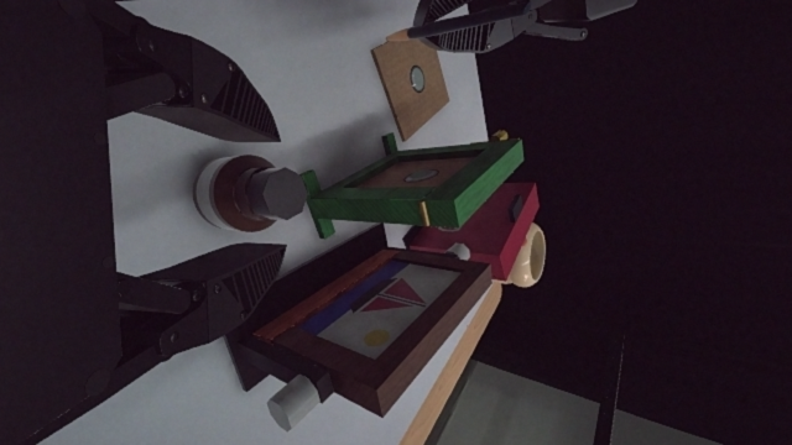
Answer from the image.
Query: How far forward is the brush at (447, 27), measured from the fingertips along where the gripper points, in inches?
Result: The brush at (447, 27) is 2 inches ahead.
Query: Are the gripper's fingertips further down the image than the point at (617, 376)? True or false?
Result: False.
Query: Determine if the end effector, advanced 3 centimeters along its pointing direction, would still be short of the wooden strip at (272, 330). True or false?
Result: true
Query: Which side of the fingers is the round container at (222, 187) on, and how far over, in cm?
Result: 4 centimeters to the left, more or less.
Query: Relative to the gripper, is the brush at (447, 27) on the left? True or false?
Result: false
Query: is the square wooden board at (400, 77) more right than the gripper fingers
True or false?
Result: true
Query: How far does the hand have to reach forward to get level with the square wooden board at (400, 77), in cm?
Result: Close to 24 centimeters.
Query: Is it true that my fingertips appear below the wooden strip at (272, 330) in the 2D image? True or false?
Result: False.
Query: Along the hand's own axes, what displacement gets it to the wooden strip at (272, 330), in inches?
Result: You'd move 1 inch to the left, 4 inches down and 2 inches forward.
